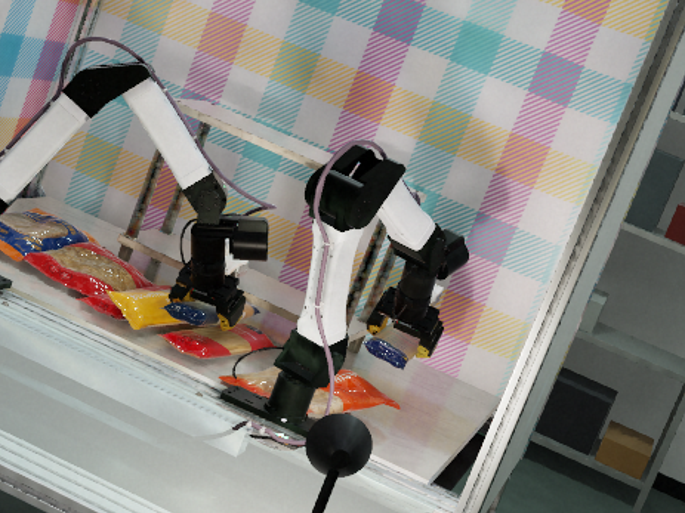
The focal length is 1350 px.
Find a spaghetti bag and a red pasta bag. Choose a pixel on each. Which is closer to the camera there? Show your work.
Spaghetti bag: at (188, 312), depth ≈ 222.3 cm
Red pasta bag: at (95, 260), depth ≈ 245.5 cm
Depths: 222.3 < 245.5
Closer to the camera: spaghetti bag
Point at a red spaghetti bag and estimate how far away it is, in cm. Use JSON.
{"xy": [213, 345], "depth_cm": 228.3}
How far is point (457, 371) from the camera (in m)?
2.83
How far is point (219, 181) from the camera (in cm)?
219.7
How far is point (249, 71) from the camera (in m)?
2.87
